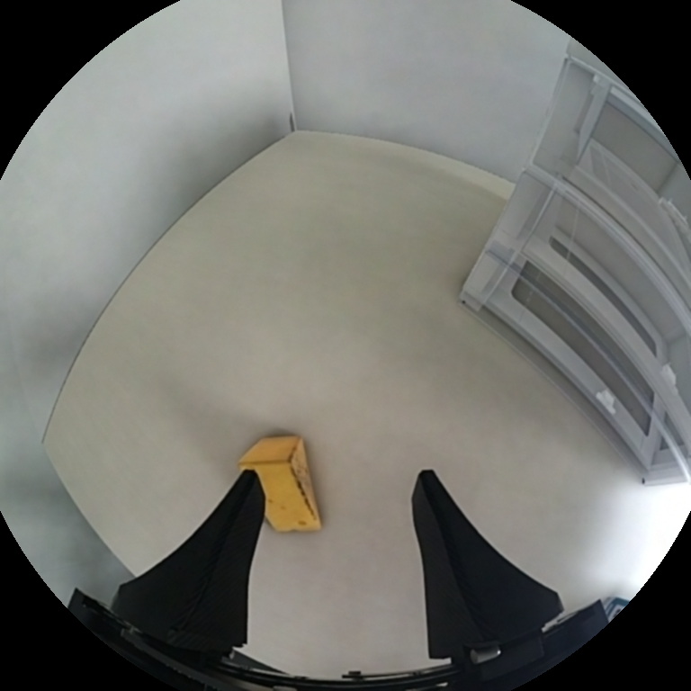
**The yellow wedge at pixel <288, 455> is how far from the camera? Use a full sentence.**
The yellow wedge at pixel <288, 455> has a depth from the camera of 14.1 centimetres.

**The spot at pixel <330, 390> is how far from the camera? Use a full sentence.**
The spot at pixel <330, 390> has a depth from the camera of 19.7 centimetres.

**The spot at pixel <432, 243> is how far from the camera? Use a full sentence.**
The spot at pixel <432, 243> has a depth from the camera of 25.9 centimetres.

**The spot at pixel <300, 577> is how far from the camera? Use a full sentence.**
The spot at pixel <300, 577> has a depth from the camera of 13.8 centimetres.

